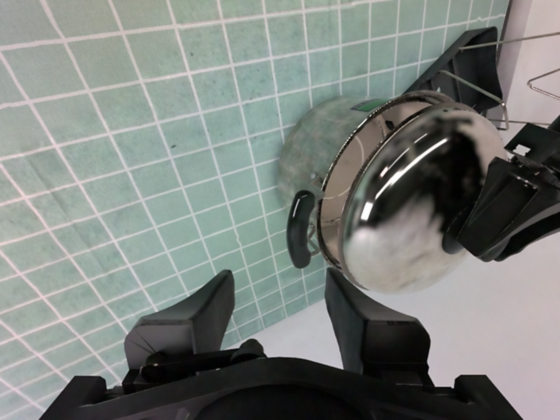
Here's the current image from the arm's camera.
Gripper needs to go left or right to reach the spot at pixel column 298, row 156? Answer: right
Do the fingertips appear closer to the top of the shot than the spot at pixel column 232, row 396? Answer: yes
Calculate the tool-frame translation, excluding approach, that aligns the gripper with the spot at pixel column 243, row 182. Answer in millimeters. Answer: 48 millimeters left, 21 millimeters up
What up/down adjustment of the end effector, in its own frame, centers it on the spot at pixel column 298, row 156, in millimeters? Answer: 60 millimeters up
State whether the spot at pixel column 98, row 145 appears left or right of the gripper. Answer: left
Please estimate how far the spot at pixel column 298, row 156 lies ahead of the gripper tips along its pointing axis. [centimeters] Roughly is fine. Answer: around 17 centimeters
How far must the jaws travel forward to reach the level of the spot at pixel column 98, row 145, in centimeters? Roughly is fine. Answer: around 13 centimeters
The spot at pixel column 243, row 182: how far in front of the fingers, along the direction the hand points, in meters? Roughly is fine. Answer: around 0.20 meters
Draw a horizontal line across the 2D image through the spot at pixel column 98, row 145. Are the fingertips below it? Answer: yes
